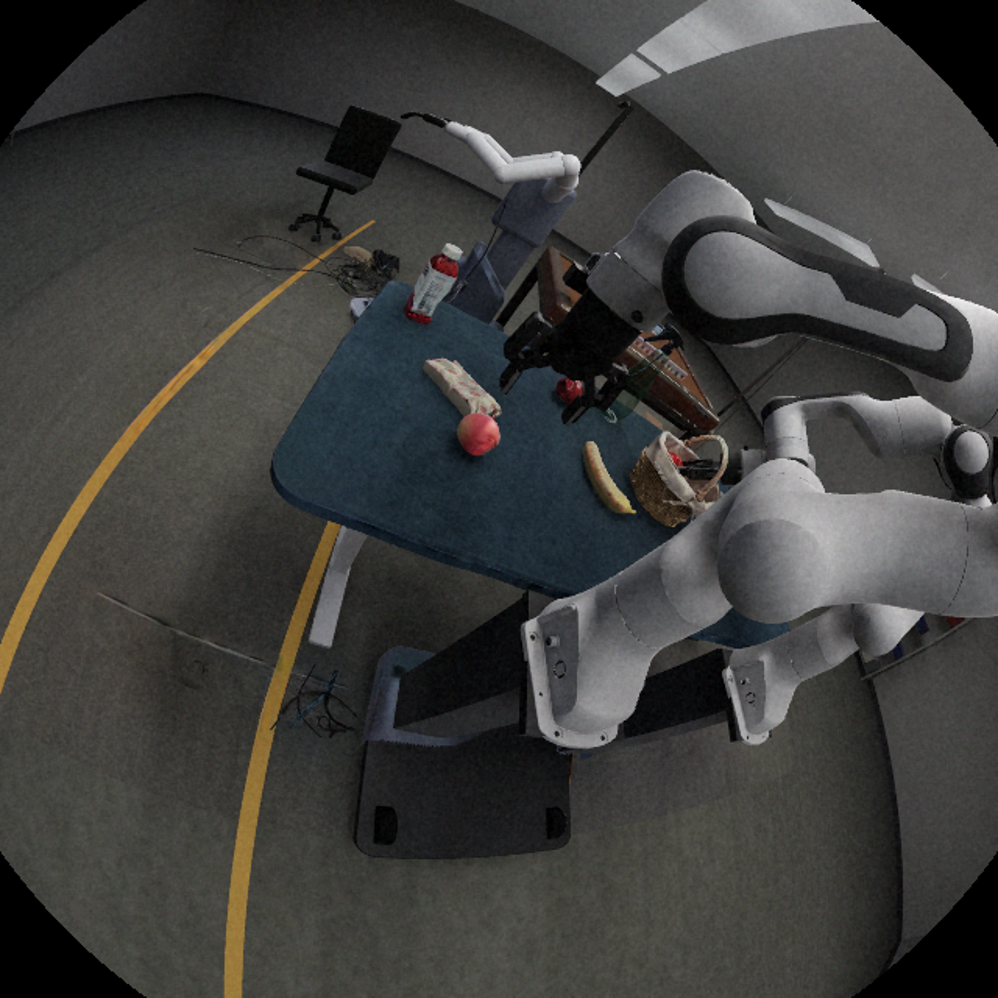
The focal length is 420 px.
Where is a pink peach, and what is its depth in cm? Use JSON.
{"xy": [477, 440], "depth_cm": 65.9}
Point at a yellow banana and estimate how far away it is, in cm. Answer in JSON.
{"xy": [598, 479], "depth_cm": 82.4}
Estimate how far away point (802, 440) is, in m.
0.692
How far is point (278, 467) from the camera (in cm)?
49.0
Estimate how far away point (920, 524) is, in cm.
23.1
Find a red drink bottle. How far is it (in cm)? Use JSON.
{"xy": [421, 295], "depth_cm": 80.5}
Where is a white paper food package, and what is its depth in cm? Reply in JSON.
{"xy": [470, 395], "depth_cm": 74.1}
